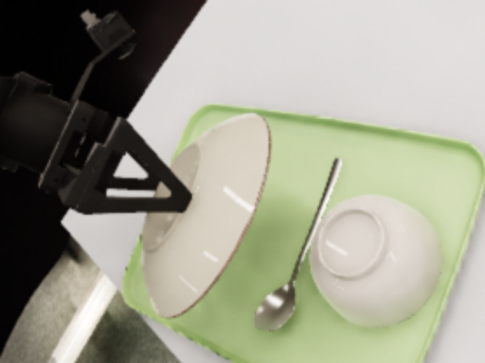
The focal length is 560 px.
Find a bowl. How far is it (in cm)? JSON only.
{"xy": [391, 262], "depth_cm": 41.9}
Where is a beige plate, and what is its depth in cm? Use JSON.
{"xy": [220, 171], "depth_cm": 38.8}
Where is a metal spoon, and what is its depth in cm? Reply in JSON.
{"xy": [278, 306], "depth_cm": 53.2}
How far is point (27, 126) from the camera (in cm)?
36.0
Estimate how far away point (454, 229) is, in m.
0.451
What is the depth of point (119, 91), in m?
1.588
